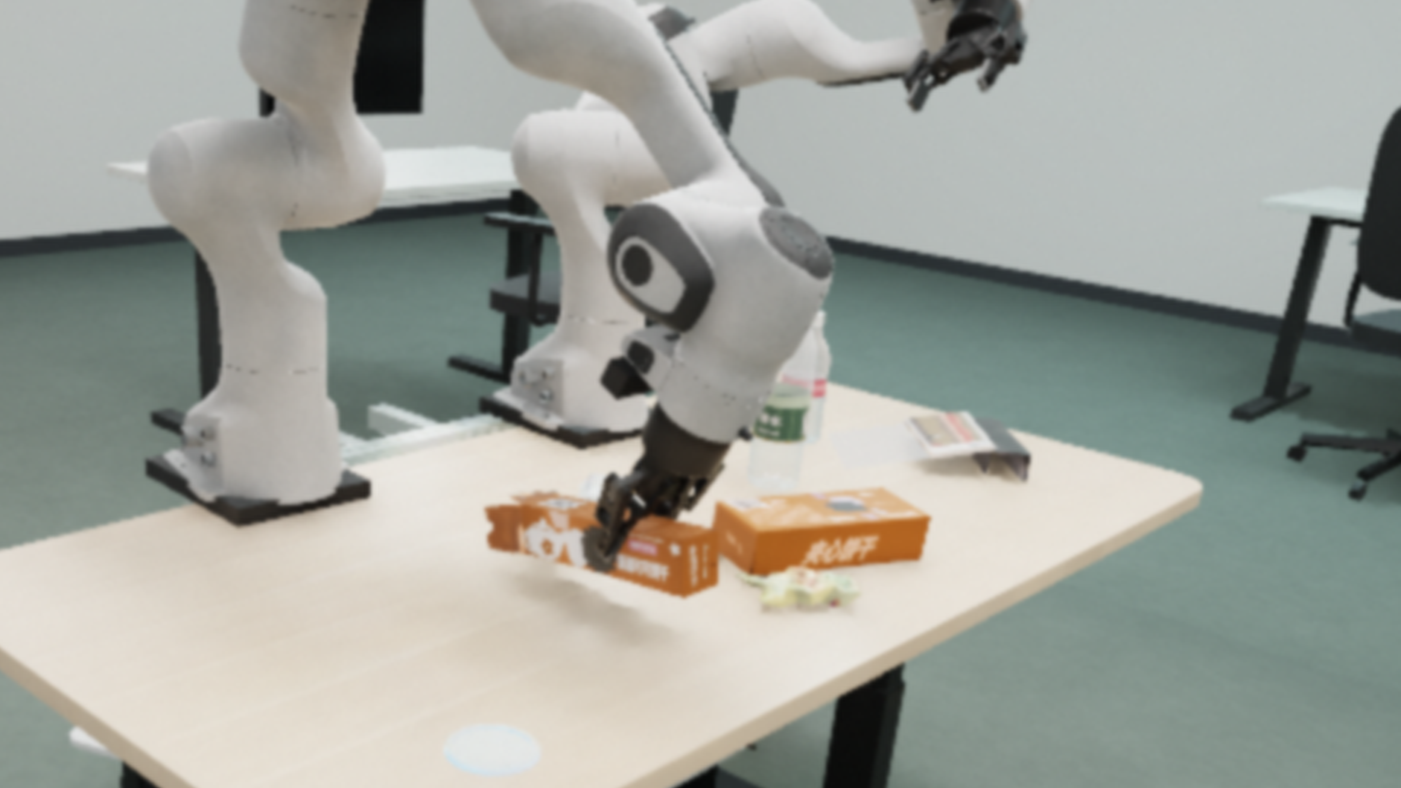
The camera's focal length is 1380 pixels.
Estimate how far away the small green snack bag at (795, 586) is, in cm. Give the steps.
True size ≈ 10.7 cm
Endpoints: (750, 586), (860, 586)
Size in pixels = 860 − 750 = 110 px
Depth = focal length × true size / size in pixels = 1380 × 10.7 / 110 = 134.2 cm
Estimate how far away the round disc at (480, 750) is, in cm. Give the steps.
True size ≈ 7.3 cm
Endpoints: (444, 750), (539, 750)
Size in pixels = 539 − 444 = 95 px
Depth = focal length × true size / size in pixels = 1380 × 7.3 / 95 = 106.0 cm
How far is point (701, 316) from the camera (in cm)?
109.5
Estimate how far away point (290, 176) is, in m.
1.37
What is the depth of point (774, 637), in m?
1.28
